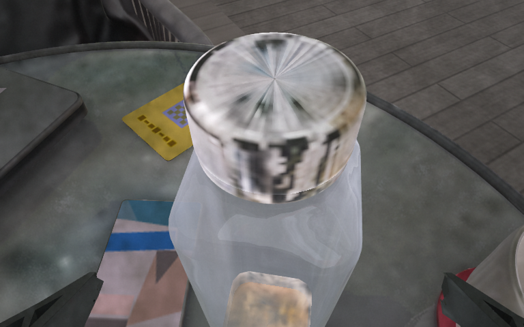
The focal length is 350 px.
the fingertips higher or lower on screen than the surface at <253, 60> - Lower.
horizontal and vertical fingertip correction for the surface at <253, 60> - 0.2 in left, 2.2 in up.
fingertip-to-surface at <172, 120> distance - 10.8 in.
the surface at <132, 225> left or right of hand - Left.
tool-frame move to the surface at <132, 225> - 3.9 in left, 3.1 in down, 5.9 in forward.
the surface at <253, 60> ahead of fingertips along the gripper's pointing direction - 0.4 in.
